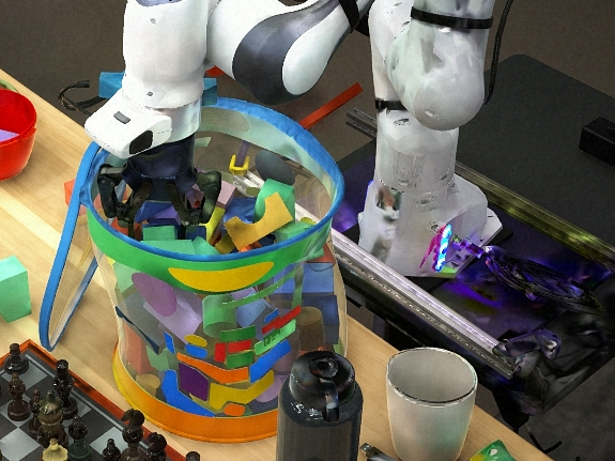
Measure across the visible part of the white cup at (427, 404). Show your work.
Real span ≈ 9.6 cm
Opposite edges: (387, 404), (473, 404)
Apparent span = 473 − 387 = 86 px
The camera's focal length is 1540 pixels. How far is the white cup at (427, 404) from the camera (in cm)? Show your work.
Distance from the camera = focal length × real span / apparent span = 1540 × 9.6 / 86 = 171.9 cm
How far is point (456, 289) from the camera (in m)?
2.21
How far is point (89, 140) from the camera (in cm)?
227.8
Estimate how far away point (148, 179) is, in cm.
173.2
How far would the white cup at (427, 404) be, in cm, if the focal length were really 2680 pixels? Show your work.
Distance from the camera = focal length × real span / apparent span = 2680 × 9.6 / 86 = 299.2 cm
